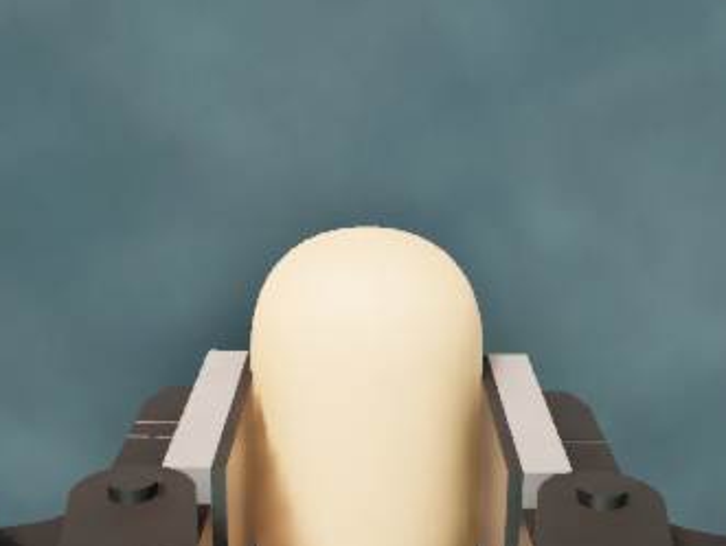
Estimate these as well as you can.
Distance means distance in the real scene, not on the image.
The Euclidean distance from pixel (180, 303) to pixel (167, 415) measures 1.1 in.
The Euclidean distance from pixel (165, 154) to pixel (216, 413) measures 1.8 in.
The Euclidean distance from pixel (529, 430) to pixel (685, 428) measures 2.3 in.
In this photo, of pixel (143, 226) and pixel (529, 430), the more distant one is pixel (143, 226).
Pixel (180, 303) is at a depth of 6.6 in.
